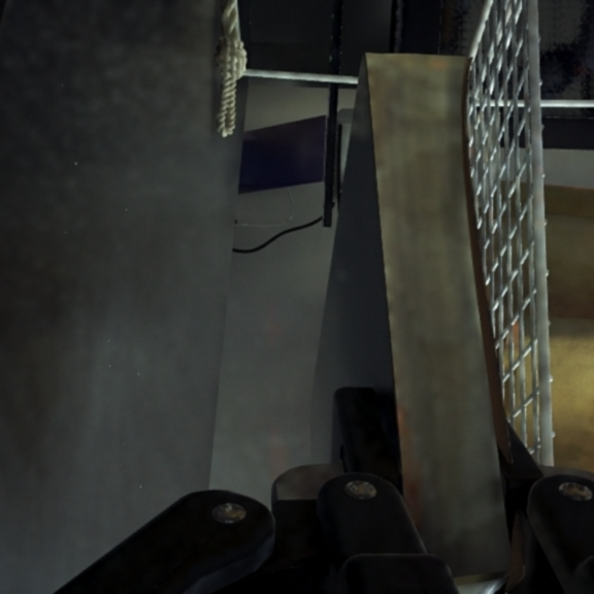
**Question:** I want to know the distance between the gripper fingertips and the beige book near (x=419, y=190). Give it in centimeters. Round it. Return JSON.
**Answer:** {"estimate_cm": 5}

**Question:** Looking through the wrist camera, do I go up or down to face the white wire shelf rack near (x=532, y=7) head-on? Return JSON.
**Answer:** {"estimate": "up"}

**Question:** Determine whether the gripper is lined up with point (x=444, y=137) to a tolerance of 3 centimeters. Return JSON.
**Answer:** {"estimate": false}

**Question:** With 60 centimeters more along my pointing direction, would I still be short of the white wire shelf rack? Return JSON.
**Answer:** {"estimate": false}

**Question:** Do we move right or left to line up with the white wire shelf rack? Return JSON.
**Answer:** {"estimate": "right"}

